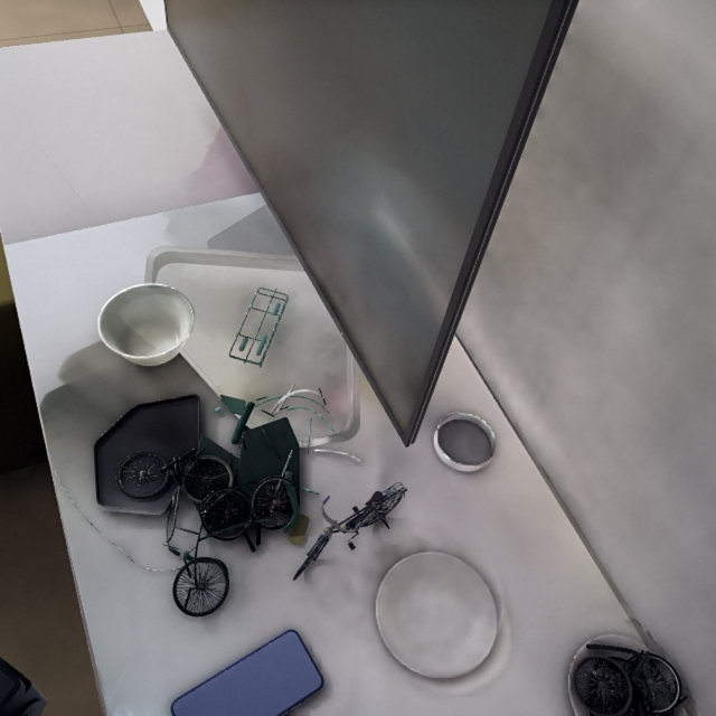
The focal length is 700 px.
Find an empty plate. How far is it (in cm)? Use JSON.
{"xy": [414, 619], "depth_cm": 83.2}
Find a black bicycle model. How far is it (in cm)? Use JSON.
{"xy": [377, 495], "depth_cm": 81.9}
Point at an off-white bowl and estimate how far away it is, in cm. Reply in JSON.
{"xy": [122, 327], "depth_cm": 100.6}
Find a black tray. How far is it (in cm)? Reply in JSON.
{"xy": [171, 435], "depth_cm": 92.2}
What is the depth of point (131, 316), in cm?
101.4
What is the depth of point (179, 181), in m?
1.223
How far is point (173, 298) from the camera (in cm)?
100.5
